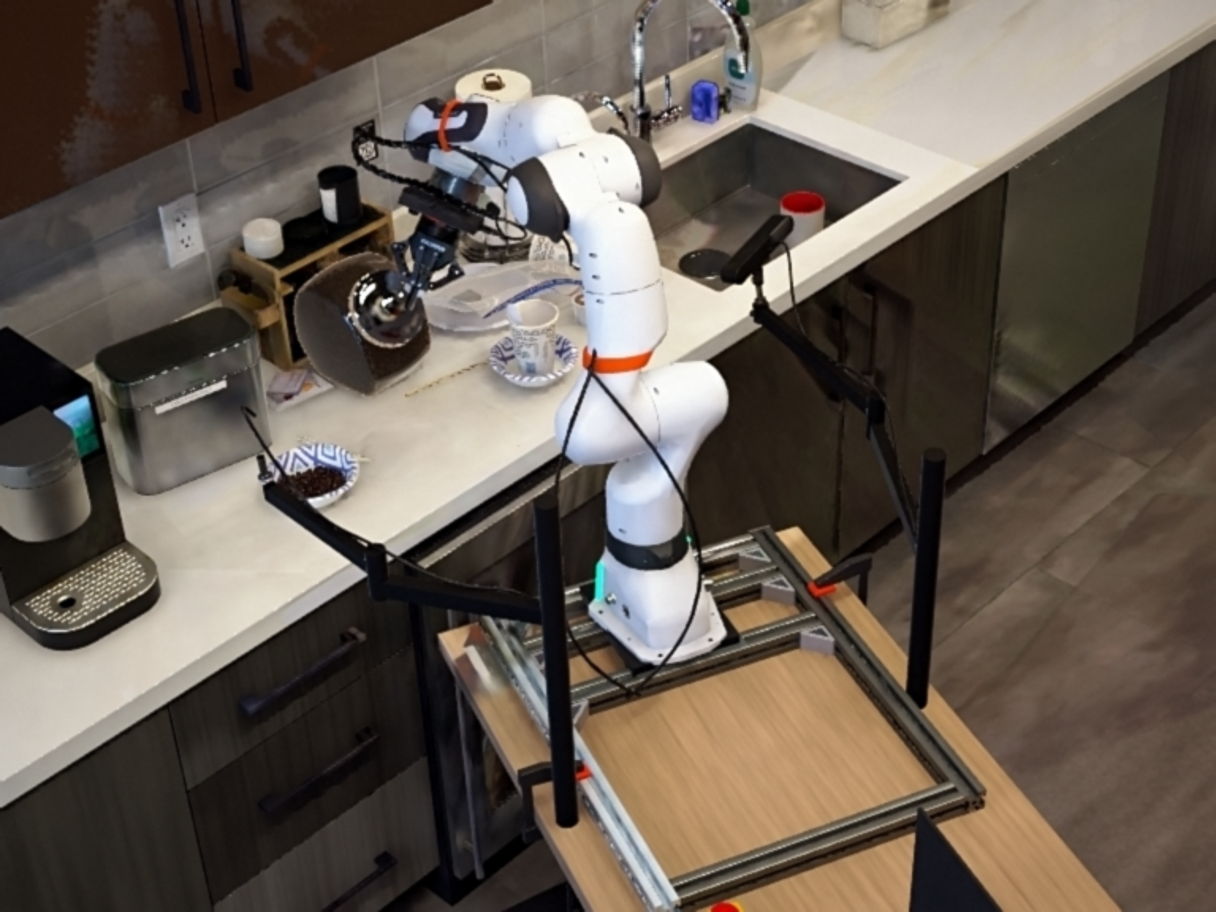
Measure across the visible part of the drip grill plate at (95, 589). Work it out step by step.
Physical size ≈ 19.8 cm
Edges: (33, 623), (150, 558)
Size in the image = sqrt((150 - 33)^2 + (623 - 558)^2) = 134 px
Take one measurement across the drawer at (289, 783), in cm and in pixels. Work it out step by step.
Physical size ≈ 44.2 cm
Edges: (199, 848), (419, 691)
Size in the image = sqrt((419 - 199)^2 + (848 - 691)^2) = 270 px
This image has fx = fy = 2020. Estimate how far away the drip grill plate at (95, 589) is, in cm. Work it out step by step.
Depth = focal length * physical size / size in the image = 2020 * 19.8 / 134 = 298.5 cm
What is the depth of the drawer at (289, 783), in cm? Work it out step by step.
Depth = focal length * physical size / size in the image = 2020 * 44.2 / 270 = 330.7 cm
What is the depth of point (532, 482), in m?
3.275
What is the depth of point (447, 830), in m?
3.479
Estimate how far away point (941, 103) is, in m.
4.190
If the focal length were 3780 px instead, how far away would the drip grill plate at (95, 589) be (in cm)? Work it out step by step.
Depth = focal length * physical size / size in the image = 3780 * 19.8 / 134 = 558.5 cm
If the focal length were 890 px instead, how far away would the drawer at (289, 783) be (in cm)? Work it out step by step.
Depth = focal length * physical size / size in the image = 890 * 44.2 / 270 = 145.7 cm
